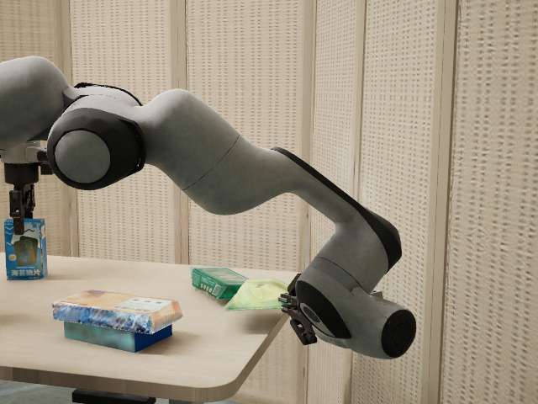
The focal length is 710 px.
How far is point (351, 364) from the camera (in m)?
1.902
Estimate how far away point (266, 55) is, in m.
2.367
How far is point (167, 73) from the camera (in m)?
2.556
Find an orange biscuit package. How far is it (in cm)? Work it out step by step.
Position in the image: (104, 315)
Opposite edges: (52, 303), (179, 319)
Span in pixels = sqrt((179 - 52)**2 + (319 - 303)**2) = 128 px
Real span ~ 23.2 cm
Depth = focal length * real span / span in pixels = 710 * 23.2 / 128 = 128.7 cm
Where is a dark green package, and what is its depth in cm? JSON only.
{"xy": [215, 284], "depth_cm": 149.9}
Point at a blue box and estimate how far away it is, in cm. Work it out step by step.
Position in the image: (25, 263)
Opposite edges: (5, 250), (46, 248)
Span in pixels = sqrt((46 - 5)**2 + (250 - 248)**2) = 41 px
Real span ~ 9.0 cm
Depth = focal length * real span / span in pixels = 710 * 9.0 / 41 = 155.9 cm
